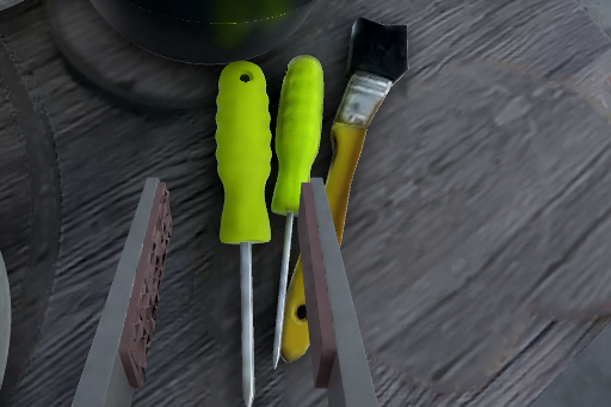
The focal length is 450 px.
Query: Determine whether the gripper is lined up with the small green screwdriver at pixel x=307, y=127 to a tolerance of 1.5 cm. Return a boolean.
Result: false
Query: The green screwdriver at pixel x=244, y=100 or the paint brush at pixel x=388, y=51: which one is nearer the fingertips?
Result: the green screwdriver
Query: In order to align with pixel x=13, y=204, should the arm translate left or right?
Result: left
Query: Looking at the image, how far left or right of the fingertips is pixel x=580, y=87? Answer in centimetres.
Result: 19.5 cm right
